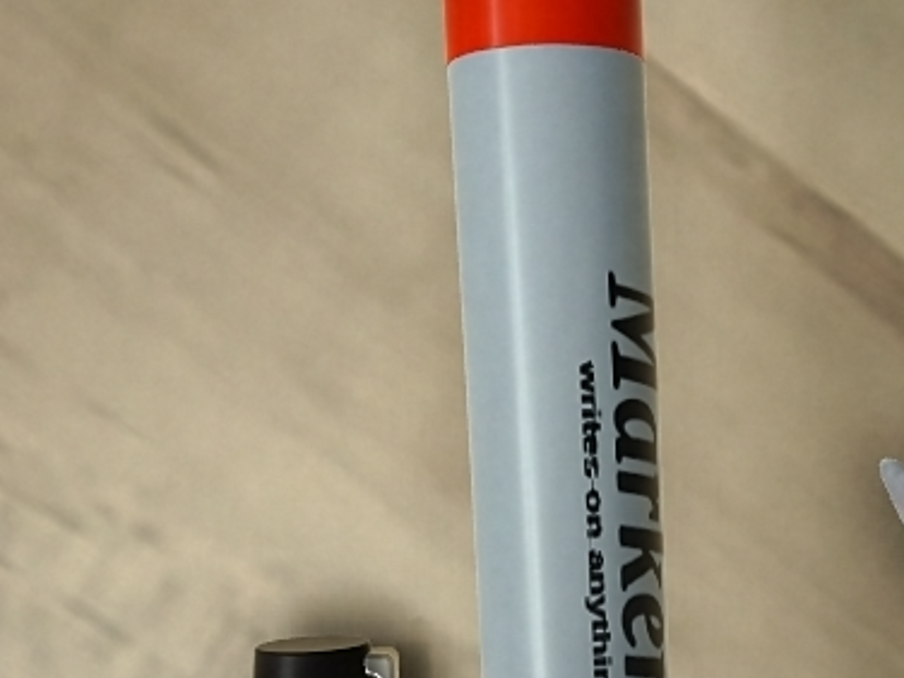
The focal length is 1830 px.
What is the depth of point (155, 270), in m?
0.168
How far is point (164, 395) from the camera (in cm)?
16.9
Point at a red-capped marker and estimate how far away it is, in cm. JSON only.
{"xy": [571, 465], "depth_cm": 12.3}
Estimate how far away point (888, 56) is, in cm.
16.6
